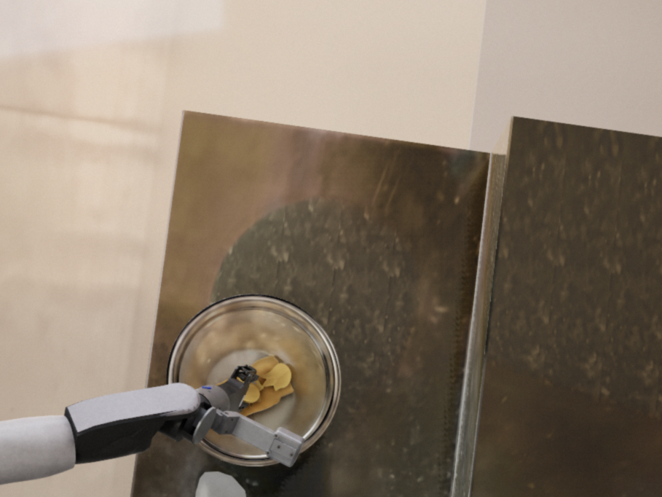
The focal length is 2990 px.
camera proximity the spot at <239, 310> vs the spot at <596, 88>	The spot at <239, 310>.
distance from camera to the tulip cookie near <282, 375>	4.5 meters.
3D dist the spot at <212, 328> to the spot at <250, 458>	0.2 meters.
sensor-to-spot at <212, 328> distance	4.5 meters.
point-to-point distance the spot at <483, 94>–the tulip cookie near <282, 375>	1.2 meters.
